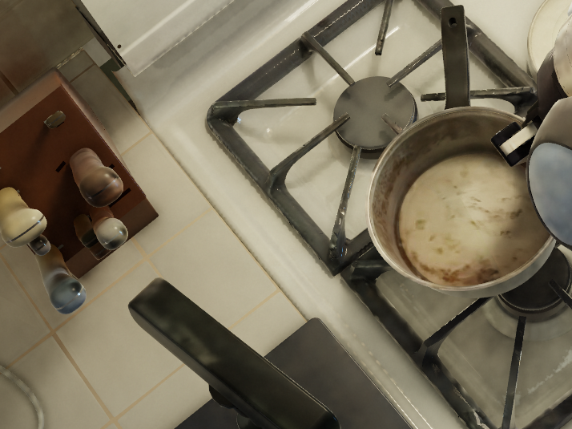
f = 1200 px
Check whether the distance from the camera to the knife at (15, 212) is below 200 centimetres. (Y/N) Y
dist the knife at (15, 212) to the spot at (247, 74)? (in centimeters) 40.7 centimetres
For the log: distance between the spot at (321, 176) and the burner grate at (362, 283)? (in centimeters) 14.7 centimetres
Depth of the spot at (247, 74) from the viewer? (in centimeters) 121.7 centimetres
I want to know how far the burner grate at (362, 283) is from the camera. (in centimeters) 108.0 centimetres
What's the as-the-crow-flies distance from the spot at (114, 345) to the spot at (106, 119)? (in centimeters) 24.2 centimetres
